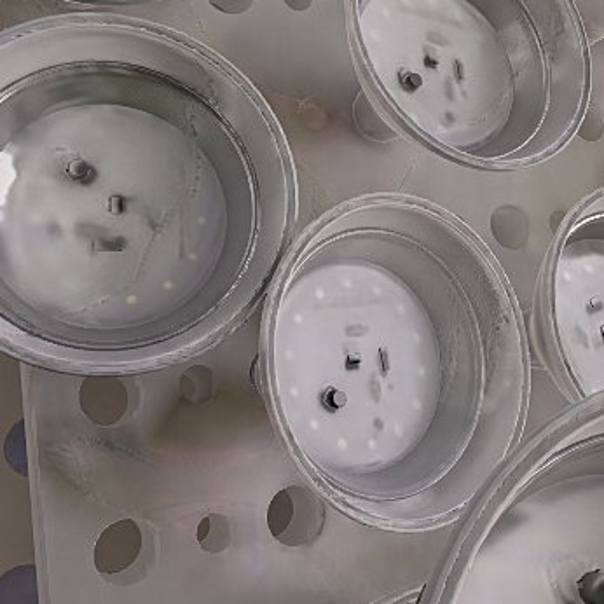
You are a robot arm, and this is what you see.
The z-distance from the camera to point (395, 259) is 32 cm.
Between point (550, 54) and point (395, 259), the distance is 13 cm.
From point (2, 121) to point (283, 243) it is 10 cm.
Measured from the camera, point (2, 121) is 28 cm away.
